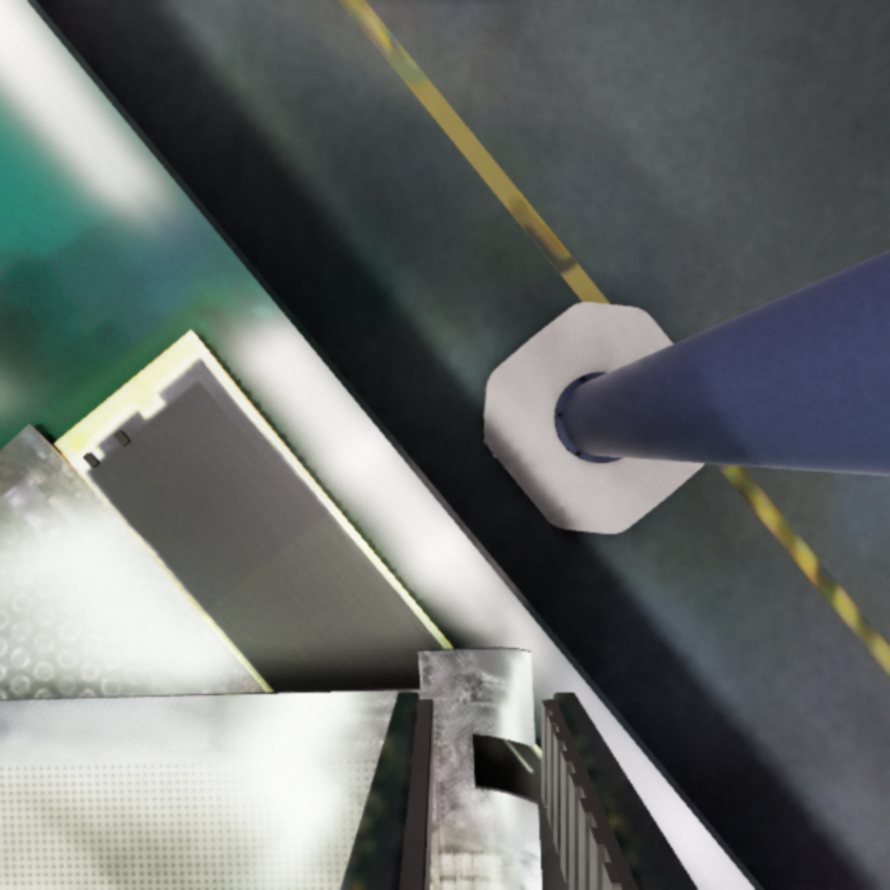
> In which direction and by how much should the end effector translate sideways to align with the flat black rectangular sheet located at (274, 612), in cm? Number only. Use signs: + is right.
-7.3
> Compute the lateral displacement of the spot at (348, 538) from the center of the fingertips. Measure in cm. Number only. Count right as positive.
-4.5
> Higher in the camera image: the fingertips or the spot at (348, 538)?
the spot at (348, 538)
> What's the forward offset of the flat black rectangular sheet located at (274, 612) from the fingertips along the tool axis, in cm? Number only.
6.2
